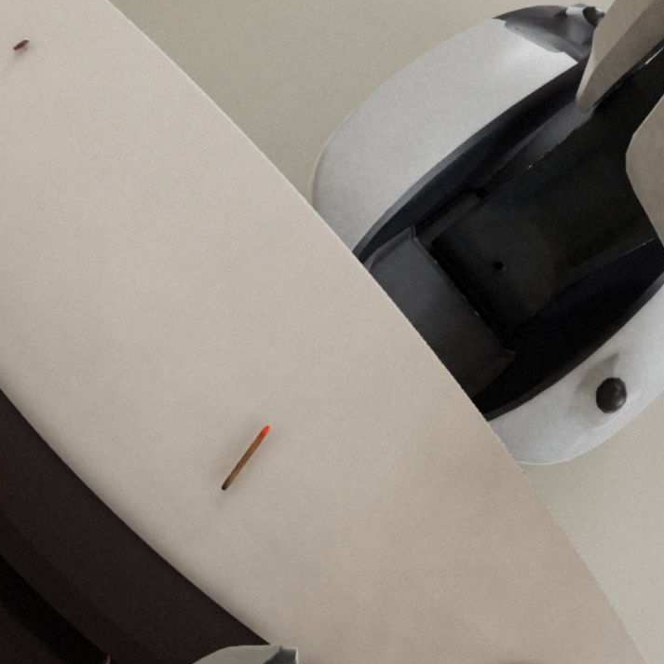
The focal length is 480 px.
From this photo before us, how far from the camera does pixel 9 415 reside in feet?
0.451

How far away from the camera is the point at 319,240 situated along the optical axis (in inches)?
5.94

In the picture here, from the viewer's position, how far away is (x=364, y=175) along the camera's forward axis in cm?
56.5

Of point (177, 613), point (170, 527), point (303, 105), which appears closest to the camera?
point (177, 613)

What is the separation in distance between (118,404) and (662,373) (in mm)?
691

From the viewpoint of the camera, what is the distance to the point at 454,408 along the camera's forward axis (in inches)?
5.92

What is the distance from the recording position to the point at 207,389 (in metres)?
0.148

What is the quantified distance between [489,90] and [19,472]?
2.110ft

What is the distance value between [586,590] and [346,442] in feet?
0.382

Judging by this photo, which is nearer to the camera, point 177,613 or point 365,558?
point 177,613

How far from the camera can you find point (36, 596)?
124 millimetres

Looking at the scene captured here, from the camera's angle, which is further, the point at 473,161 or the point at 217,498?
the point at 473,161

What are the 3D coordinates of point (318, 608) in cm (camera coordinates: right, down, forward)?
(-0.4, 9.6, 14.6)

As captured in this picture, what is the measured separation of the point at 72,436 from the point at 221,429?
0.055 metres

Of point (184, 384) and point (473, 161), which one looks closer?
point (184, 384)

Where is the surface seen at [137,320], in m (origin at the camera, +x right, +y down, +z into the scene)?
(-0.064, -0.005, 0.148)

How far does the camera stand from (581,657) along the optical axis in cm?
14.9

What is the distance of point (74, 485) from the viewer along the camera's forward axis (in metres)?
0.139

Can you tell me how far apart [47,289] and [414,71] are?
0.593 m

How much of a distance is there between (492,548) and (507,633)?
1.58 inches

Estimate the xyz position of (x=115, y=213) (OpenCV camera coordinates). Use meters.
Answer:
(-0.073, -0.042, 0.149)

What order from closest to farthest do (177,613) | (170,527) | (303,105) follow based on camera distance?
1. (177,613)
2. (170,527)
3. (303,105)

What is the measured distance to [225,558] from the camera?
0.146m
